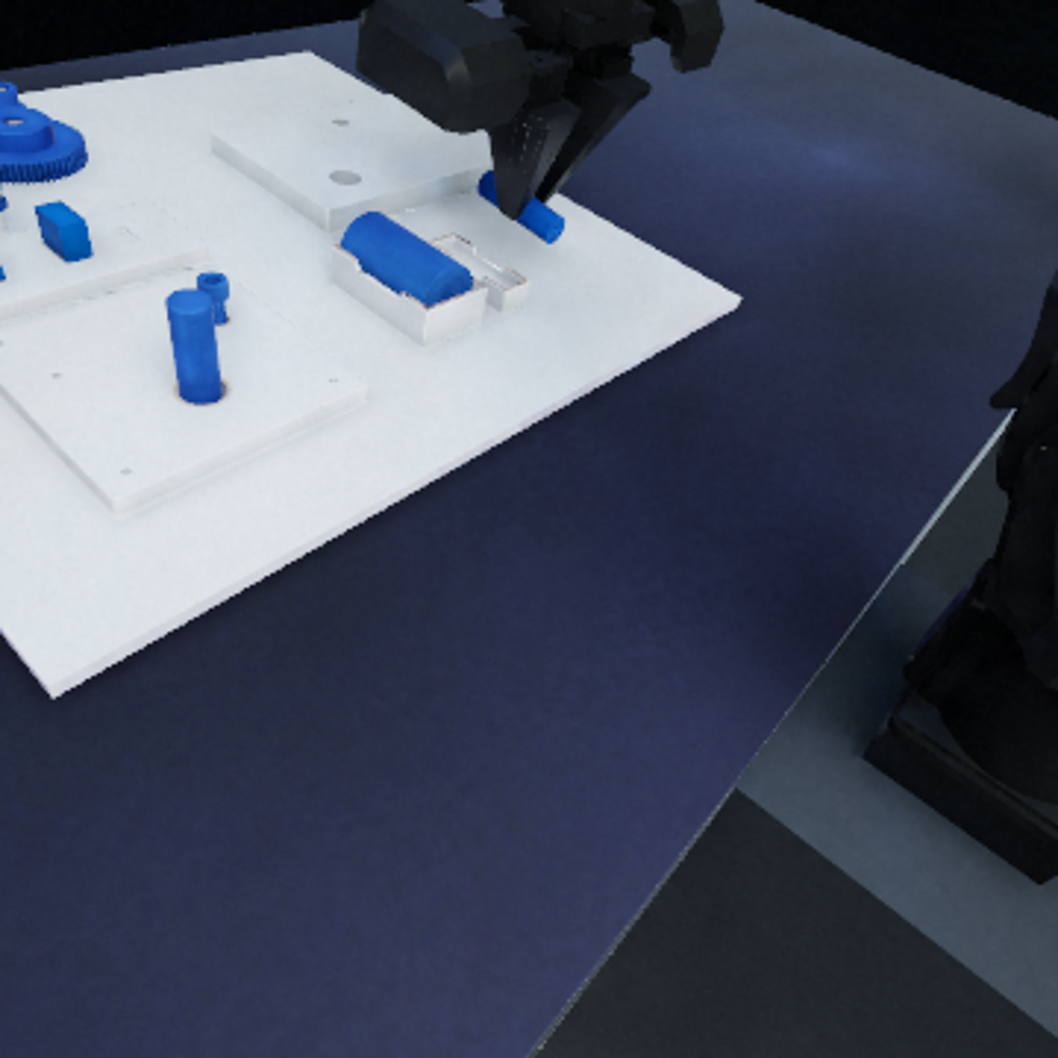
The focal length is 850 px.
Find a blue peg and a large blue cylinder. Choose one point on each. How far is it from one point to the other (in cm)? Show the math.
Blue peg: pixel (204, 389), depth ≈ 32.1 cm
Large blue cylinder: pixel (380, 254), depth ≈ 38.6 cm
Gap in the image plane ≈ 9.1 cm
Depth gap = 38.6 - 32.1 = 6.5 cm
Straight-line distance = √(gap in the image plane² + depth gap²) = √(9.1² + 6.5²) = 11.2 cm
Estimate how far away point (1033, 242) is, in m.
0.608
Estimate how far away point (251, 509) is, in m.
0.303
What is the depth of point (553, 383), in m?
0.385
